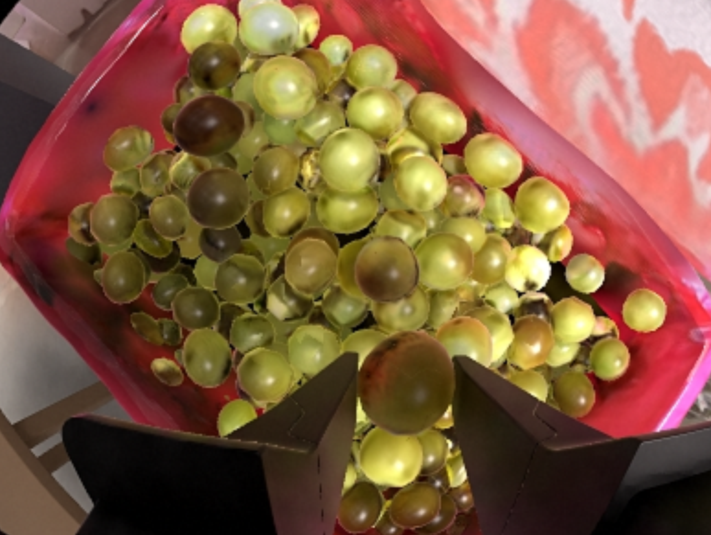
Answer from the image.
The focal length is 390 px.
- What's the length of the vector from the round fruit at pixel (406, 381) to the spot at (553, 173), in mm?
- ~150 mm
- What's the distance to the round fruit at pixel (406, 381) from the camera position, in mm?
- ~88 mm
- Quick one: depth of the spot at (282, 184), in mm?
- ~199 mm
